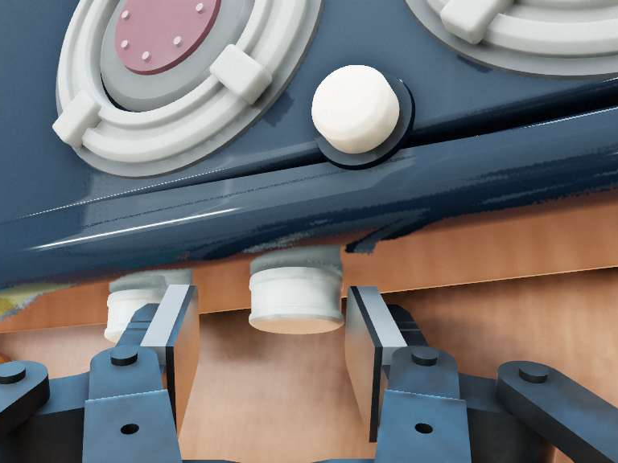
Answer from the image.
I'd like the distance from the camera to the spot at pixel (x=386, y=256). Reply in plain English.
It's roughly 0.15m from the lens.
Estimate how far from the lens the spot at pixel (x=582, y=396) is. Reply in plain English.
Looks like 0.10m.
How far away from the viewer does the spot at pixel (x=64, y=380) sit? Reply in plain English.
Looks like 0.11m.
